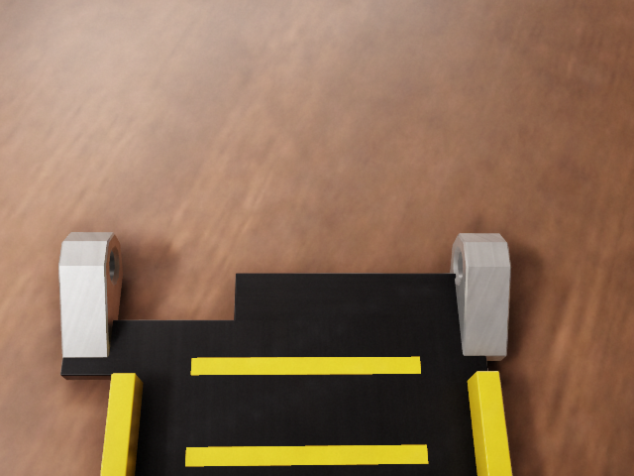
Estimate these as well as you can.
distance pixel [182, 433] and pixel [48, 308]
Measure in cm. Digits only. 3.6
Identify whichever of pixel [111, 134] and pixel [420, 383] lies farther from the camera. pixel [111, 134]
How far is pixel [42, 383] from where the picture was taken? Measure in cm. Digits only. 12.0
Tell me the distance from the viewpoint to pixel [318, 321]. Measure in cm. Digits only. 12.2
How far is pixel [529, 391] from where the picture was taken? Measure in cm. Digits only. 12.3
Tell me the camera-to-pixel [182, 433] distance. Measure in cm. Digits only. 11.3
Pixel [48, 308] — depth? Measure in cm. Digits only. 12.5
